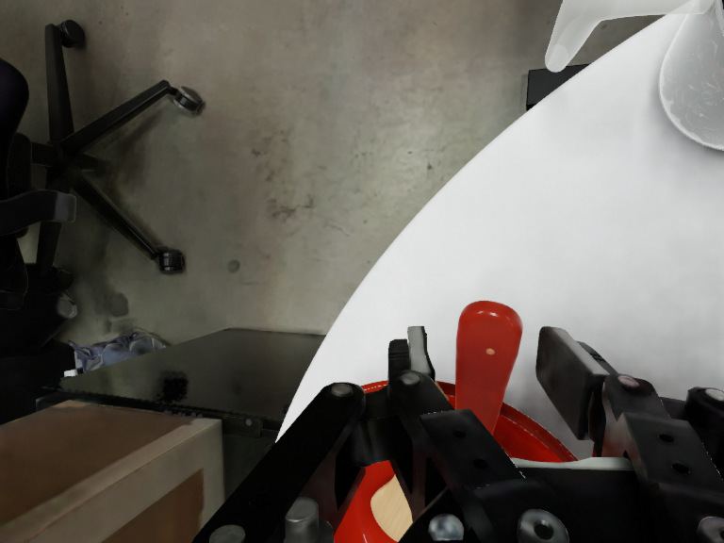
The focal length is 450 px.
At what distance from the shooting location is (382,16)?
0.941m

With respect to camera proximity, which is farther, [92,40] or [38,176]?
[38,176]

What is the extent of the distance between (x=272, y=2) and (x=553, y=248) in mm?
1045

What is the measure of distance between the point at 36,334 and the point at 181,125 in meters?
0.686

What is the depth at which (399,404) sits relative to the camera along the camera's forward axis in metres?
0.110

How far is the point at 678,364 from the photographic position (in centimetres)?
20.9

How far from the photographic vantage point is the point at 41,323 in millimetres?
1199

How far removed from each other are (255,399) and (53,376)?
3.002ft

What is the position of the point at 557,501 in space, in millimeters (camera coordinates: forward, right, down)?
(69, 30, 35)

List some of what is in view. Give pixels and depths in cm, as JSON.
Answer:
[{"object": "red handled spoon", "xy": [480, 350], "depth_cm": 15.3}, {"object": "desk chair", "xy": [16, 208], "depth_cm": 75.3}]

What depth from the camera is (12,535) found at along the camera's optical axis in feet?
1.114

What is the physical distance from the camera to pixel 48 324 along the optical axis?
3.976 feet

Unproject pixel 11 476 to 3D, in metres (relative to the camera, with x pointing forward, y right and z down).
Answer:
(0.432, -0.339, 0.199)

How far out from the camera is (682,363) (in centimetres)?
20.8

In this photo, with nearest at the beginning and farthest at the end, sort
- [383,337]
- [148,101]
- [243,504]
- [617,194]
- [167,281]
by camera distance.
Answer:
[243,504] → [617,194] → [383,337] → [148,101] → [167,281]

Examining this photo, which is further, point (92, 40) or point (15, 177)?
point (92, 40)

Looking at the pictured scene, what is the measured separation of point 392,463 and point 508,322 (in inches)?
2.18

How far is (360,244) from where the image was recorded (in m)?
0.993
